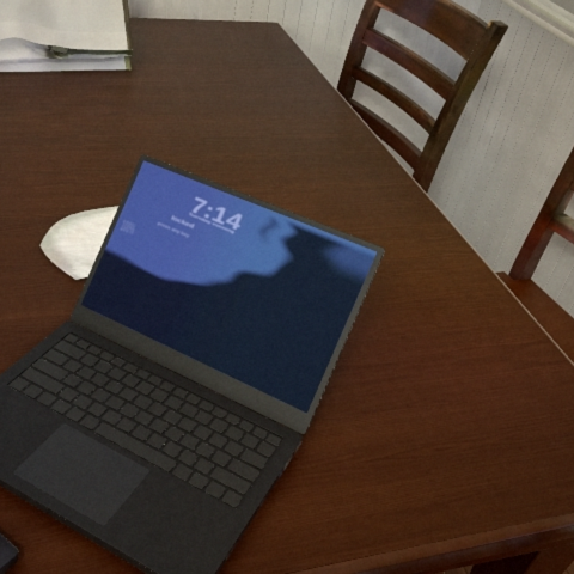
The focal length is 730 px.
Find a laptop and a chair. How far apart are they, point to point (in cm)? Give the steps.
Laptop: pixel (118, 444), depth ≈ 76.1 cm
Chair: pixel (447, 25), depth ≈ 164.4 cm
Difference across the image ≈ 95.0 cm
Depth difference = 164.4 − 76.1 = 88.3 cm
Straight-line distance = √(difference across the image² + depth difference²) = √(95.0² + 88.3²) = 129.7 cm
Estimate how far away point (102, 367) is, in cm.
84.4
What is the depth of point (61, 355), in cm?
85.1
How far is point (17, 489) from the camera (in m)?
0.704
